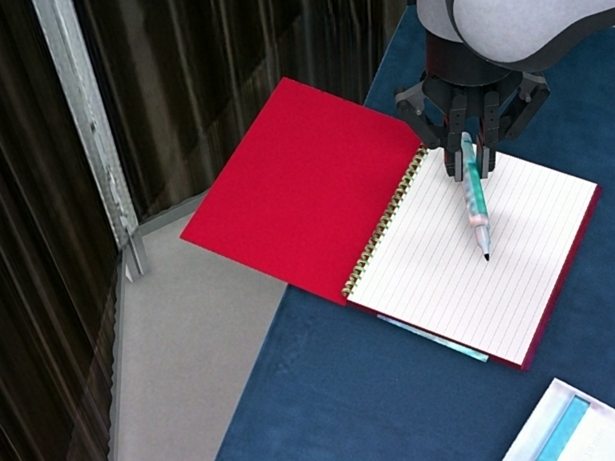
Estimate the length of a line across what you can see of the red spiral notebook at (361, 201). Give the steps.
Actual span ≈ 33.5 cm
Edges: (235, 151), (564, 282)
Span in pixels = √((564 - 235)² + (282 - 151)²) = 354 px
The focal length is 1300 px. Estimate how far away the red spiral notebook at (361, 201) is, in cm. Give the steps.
Distance from the camera = focal length × actual span / span in pixels = 1300 × 33.5 / 354 = 123.0 cm
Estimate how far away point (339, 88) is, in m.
1.98
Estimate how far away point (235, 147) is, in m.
1.95
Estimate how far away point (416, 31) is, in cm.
132.6
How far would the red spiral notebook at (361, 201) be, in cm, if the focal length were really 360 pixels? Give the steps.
Distance from the camera = focal length × actual span / span in pixels = 360 × 33.5 / 354 = 34.1 cm
